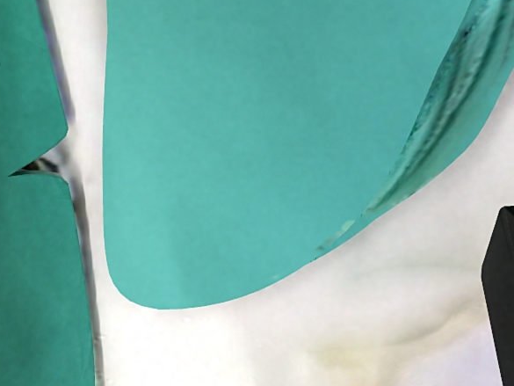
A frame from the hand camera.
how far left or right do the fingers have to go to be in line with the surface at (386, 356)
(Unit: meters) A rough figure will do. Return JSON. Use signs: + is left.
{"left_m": -0.06}
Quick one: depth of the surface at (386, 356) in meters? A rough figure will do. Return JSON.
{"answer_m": 0.25}
